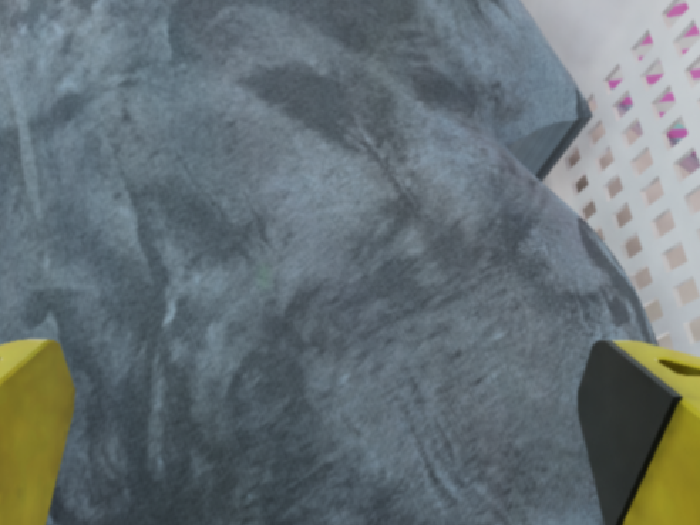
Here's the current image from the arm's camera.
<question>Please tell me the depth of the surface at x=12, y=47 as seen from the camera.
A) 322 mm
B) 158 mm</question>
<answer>B</answer>
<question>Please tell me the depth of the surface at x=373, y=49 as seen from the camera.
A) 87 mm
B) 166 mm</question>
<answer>B</answer>
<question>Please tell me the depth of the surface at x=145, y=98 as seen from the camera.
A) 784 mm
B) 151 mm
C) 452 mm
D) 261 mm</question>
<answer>B</answer>
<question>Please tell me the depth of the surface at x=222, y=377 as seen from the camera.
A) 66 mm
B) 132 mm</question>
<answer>B</answer>
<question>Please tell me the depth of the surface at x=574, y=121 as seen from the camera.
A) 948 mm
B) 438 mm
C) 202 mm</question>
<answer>C</answer>
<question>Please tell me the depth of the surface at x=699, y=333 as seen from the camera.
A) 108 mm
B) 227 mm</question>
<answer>B</answer>
